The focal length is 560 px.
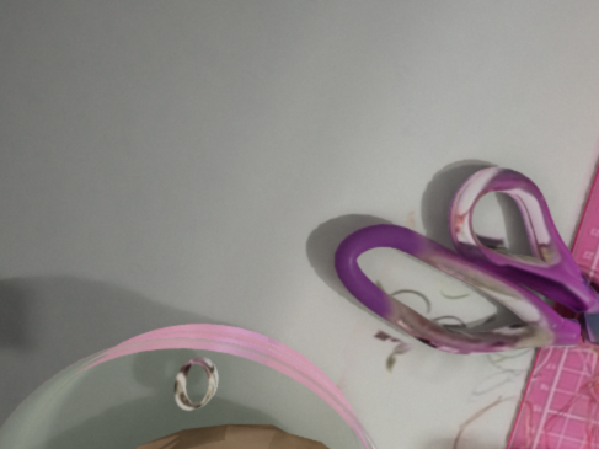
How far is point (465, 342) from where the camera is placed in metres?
0.233

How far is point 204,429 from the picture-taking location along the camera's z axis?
0.228 meters

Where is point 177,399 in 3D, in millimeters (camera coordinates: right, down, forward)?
(-50, 72, 225)

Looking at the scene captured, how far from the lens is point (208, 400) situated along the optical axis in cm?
23.1

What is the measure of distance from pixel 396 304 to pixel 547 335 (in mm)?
63

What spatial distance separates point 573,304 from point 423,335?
0.203 feet

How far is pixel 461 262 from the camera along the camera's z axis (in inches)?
9.03

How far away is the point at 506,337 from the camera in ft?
0.766

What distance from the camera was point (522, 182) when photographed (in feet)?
0.749

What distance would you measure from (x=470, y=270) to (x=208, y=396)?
4.73 inches

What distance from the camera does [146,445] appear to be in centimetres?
22.4

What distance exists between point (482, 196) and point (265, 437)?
0.131 metres

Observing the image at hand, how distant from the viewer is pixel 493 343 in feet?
0.766

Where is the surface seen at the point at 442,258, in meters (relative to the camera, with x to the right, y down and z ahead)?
(0.058, 0.014, 0.228)
